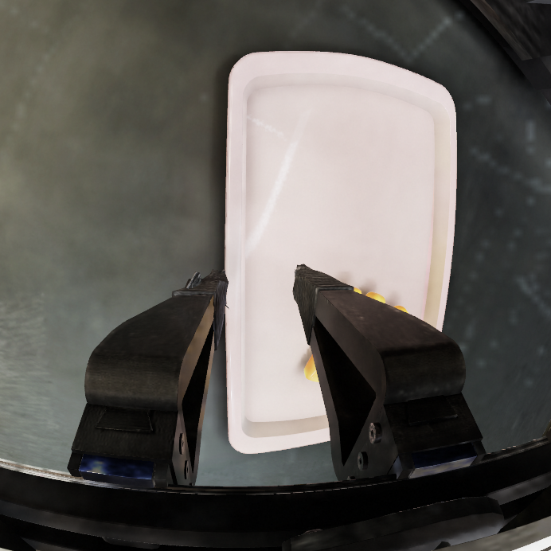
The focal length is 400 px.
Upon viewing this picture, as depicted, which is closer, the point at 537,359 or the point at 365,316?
the point at 365,316

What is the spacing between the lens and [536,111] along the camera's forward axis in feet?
0.886

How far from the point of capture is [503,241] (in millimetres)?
281

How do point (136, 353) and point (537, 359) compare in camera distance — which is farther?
point (537, 359)

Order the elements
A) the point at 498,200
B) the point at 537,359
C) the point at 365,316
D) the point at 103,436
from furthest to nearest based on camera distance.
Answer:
the point at 537,359 > the point at 498,200 > the point at 365,316 > the point at 103,436

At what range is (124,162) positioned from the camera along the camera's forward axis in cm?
16.3

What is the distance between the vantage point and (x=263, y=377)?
0.215 metres

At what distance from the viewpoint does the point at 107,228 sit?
0.548 feet

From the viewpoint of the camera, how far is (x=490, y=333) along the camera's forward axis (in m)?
0.301

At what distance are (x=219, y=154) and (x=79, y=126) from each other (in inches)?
2.63

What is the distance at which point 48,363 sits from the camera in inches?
6.71

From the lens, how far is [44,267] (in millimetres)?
160

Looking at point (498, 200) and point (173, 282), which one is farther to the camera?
point (498, 200)

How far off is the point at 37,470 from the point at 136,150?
14.1cm

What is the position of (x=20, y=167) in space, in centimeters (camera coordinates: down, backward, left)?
(-4.5, -14.4, 11.2)

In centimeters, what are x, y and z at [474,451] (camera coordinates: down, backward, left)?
(3.6, -6.8, -4.0)

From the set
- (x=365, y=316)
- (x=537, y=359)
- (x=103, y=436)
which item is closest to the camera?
(x=103, y=436)

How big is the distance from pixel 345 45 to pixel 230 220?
0.387ft

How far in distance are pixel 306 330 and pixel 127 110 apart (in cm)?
12.1

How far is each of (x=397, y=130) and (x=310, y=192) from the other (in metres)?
0.069

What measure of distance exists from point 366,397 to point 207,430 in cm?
13.0

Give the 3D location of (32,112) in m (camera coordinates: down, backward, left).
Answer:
(-0.070, -0.140, 0.106)

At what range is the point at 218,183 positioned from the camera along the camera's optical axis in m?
0.183
